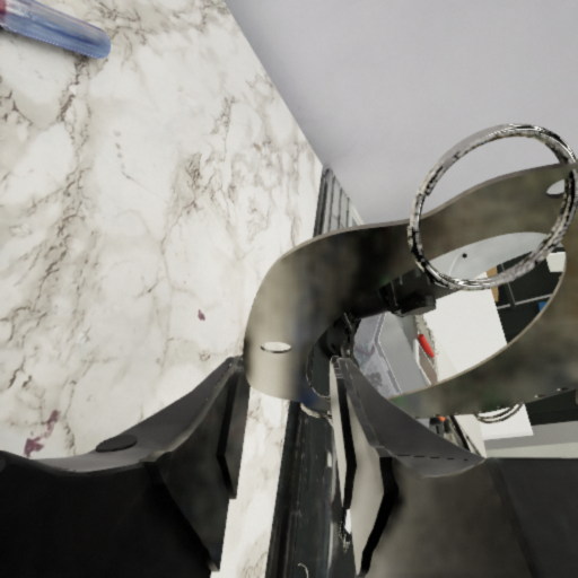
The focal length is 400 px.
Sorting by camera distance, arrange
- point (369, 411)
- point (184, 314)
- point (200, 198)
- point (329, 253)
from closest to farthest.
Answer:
point (329, 253) < point (369, 411) < point (184, 314) < point (200, 198)

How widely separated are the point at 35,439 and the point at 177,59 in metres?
0.374

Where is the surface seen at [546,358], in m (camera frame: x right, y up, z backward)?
(0.073, -0.020, -0.113)

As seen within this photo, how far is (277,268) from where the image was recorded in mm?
74

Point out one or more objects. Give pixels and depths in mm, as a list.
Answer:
- flat ring shaped plate (297, 289): 81 mm

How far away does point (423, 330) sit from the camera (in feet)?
3.302

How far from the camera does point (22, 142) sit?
0.237 m

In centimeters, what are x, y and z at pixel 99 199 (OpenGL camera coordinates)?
(-13.0, 6.2, -27.4)

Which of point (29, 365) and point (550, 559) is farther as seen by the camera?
point (29, 365)

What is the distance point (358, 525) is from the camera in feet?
0.330

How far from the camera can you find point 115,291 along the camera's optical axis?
264 mm

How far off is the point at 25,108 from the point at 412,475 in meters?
0.295

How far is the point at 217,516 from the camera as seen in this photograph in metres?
0.107

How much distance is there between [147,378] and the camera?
0.265 metres

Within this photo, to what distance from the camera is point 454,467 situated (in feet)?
0.196

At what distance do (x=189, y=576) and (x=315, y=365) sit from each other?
1.255 feet

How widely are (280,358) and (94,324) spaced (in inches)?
6.79

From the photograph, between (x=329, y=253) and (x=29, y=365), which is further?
(x=29, y=365)
